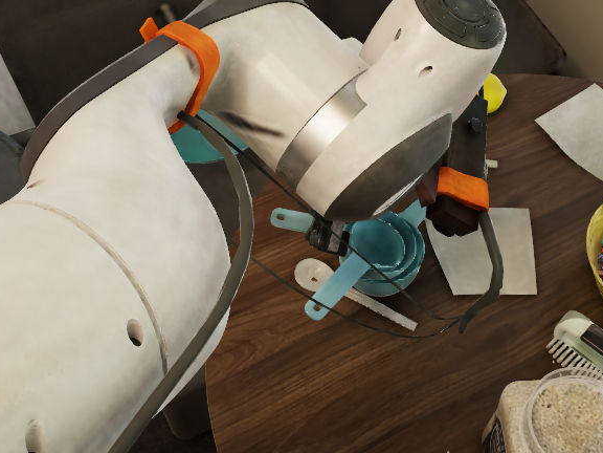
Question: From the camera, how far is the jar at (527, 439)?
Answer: 65.2 cm

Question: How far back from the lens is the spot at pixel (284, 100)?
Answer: 50.1 cm

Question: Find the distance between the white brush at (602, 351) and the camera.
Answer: 77.1 cm

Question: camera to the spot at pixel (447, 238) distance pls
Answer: 91.8 cm

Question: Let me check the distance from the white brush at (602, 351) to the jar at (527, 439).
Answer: 16.8 cm

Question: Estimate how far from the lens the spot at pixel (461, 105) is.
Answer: 55.3 cm

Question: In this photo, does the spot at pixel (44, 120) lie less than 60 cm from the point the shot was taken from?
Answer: Yes

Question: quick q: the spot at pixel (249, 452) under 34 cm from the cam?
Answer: No

